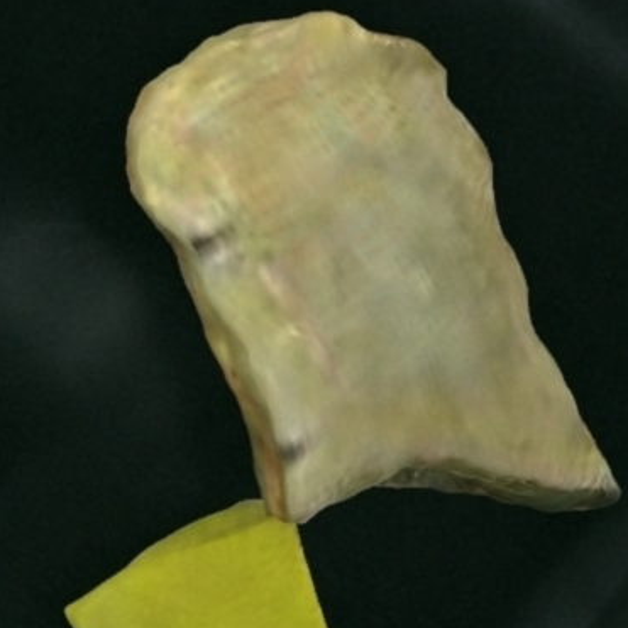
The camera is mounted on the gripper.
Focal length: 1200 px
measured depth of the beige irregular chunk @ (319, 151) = 15.6cm
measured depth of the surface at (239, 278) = 14.8cm
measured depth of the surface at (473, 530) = 18.9cm
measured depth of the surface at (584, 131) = 17.9cm
